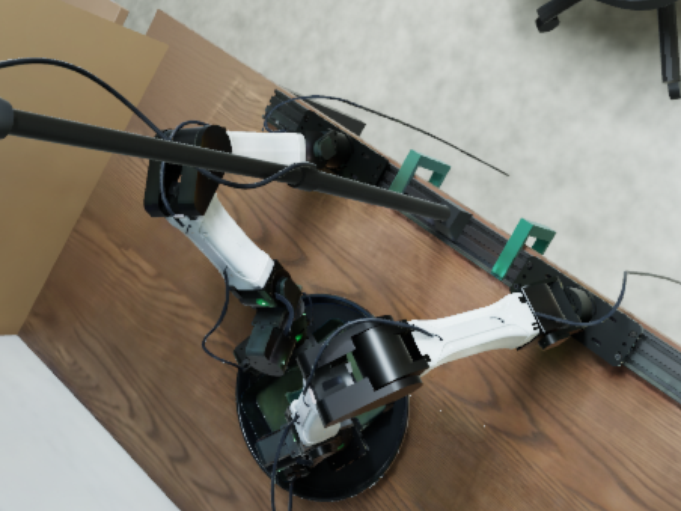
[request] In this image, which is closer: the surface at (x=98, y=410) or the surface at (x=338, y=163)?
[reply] Of the surface at (x=98, y=410) and the surface at (x=338, y=163), the camera is closer to the surface at (x=338, y=163).
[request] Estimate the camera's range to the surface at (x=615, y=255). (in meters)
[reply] The distance from the camera to the surface at (x=615, y=255) is 1.95 m.
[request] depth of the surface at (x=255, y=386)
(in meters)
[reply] The distance from the camera to the surface at (x=255, y=386) is 1.52 m.
